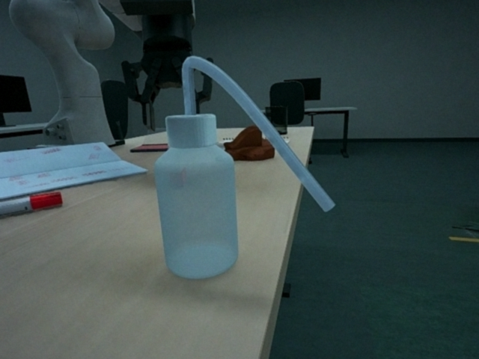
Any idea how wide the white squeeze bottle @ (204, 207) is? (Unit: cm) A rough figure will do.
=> about 5cm
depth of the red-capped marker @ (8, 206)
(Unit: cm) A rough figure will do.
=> about 31cm
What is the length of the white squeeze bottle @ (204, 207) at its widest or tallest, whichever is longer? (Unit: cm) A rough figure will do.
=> about 8cm
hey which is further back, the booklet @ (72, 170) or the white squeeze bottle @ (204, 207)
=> the booklet
